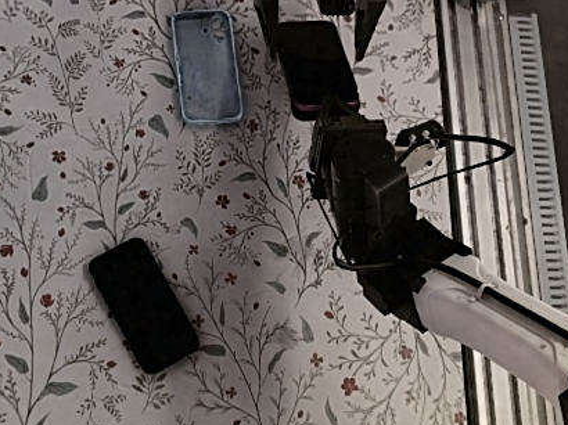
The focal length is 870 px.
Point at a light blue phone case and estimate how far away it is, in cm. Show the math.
Pixel: (214, 105)
Edge pixels: (175, 70), (236, 63)
Size in pixels = sqrt((236 - 175)**2 + (70 - 63)**2) = 61 px
True size ~ 7.8 cm
Depth = focal length * true size / size in pixels = 870 * 7.8 / 61 = 111.2 cm
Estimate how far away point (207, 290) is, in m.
1.00
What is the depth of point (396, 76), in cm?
110.3
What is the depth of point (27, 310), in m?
0.97
